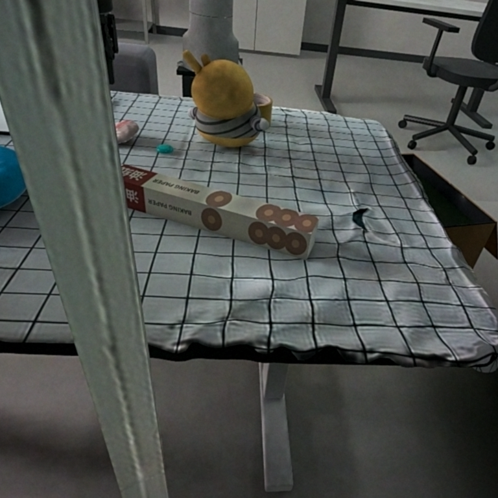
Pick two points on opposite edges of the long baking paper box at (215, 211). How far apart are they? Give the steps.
Real size ~ 5.9 cm
Edges: (210, 232), (221, 190)
Size in pixels = sqrt((221 - 210)**2 + (232 - 190)**2) = 43 px
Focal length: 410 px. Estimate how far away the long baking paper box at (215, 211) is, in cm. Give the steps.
Distance from the camera = focal length * real size / size in pixels = 410 * 5.9 / 43 = 56.3 cm
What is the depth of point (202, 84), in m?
0.684
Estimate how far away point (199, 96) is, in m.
0.692
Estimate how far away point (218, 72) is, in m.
0.677
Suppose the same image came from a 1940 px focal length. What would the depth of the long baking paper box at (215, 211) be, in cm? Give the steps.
Distance from the camera = focal length * real size / size in pixels = 1940 * 5.9 / 43 = 266.2 cm
